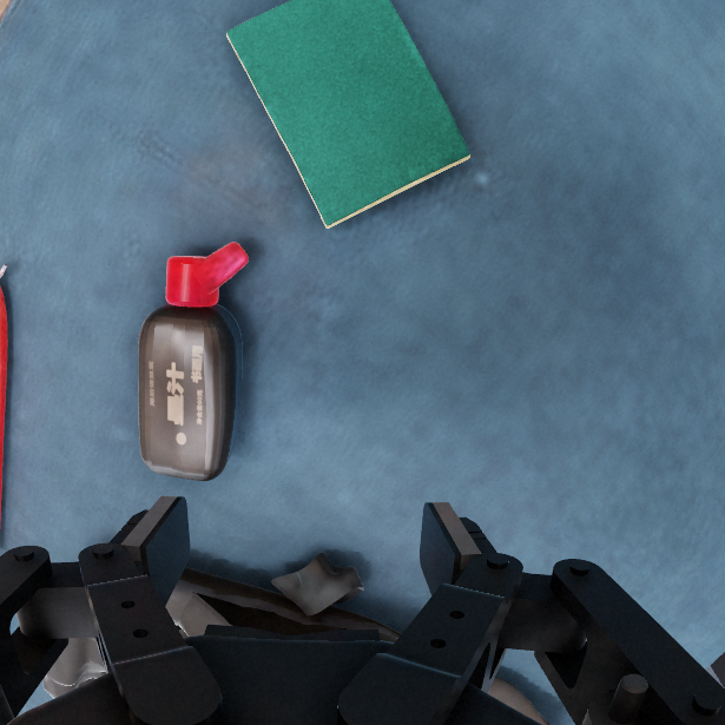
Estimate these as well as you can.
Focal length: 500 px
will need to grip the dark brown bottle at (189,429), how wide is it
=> About 0.049 metres.
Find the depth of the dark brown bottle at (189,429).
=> About 0.222 metres.
